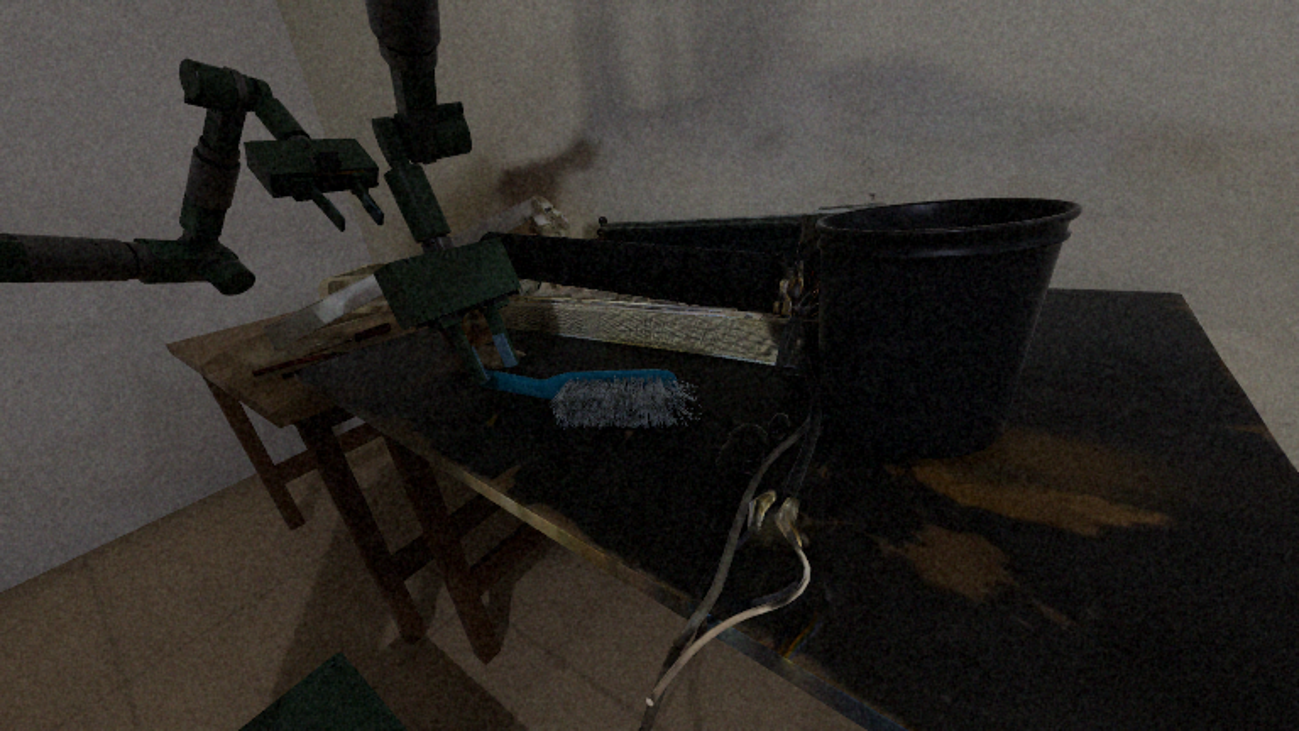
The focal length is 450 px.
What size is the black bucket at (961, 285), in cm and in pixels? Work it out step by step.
Actual size ≈ 24.1 cm
Edges: (948, 199), (955, 456)
Size in the image = √((955 - 948)² + (456 - 199)²) = 257 px
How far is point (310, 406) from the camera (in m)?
0.80
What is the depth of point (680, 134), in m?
1.03
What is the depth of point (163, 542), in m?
1.63
